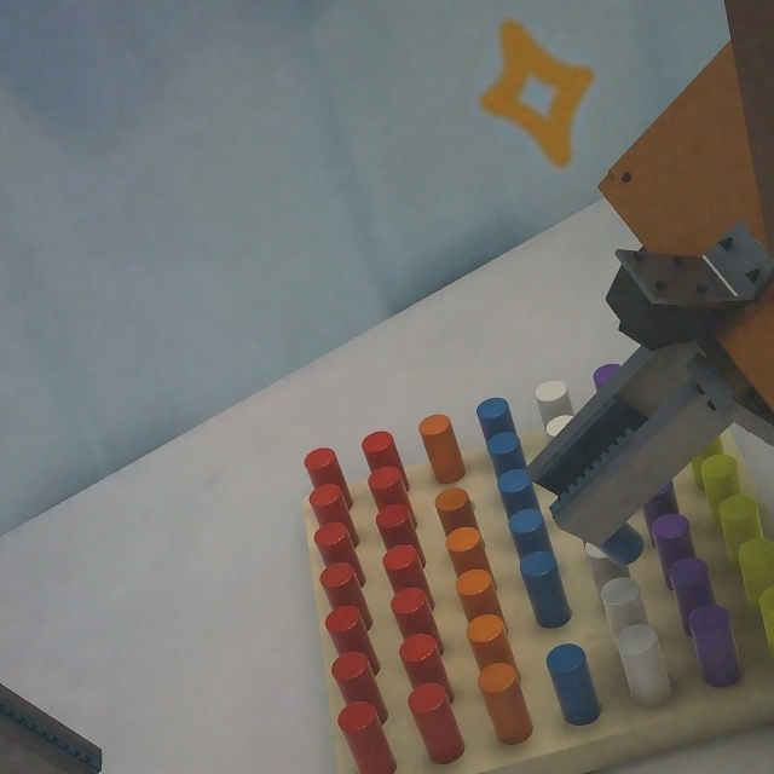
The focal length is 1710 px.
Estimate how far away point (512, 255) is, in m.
0.924
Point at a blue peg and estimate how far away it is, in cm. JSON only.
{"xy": [536, 579], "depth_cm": 65.6}
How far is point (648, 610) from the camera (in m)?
0.664
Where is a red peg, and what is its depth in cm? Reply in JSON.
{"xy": [438, 722], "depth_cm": 61.8}
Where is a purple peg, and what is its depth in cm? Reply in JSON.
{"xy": [712, 658], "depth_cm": 61.5}
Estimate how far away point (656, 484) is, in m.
0.587
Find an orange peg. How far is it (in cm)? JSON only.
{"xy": [439, 429], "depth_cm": 74.4}
